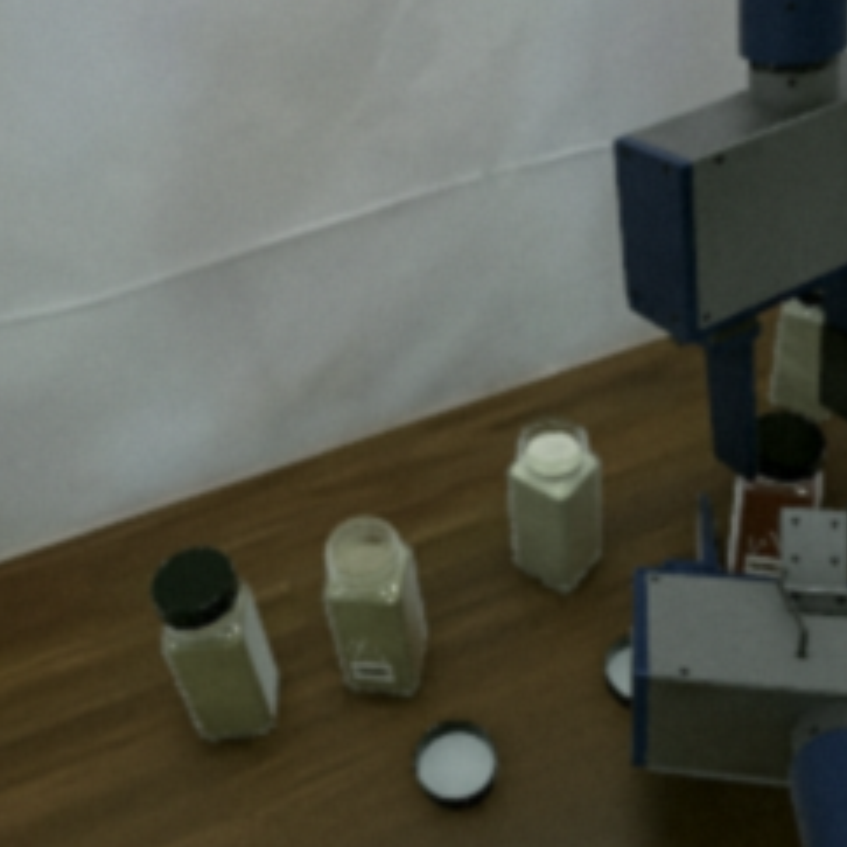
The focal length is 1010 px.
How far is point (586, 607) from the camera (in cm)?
56.8
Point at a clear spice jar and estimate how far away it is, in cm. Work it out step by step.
Location: (239, 666)
Opposite edges: (178, 689), (269, 650)
Span in the image = √((269 - 178)² + (689 - 650)²) = 99 px
True span ≈ 5.0 cm
Depth = focal length · true span / span in the image = 1010 · 5.0 / 99 = 51.0 cm
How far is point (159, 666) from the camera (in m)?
0.569
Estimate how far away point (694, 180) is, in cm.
39.0
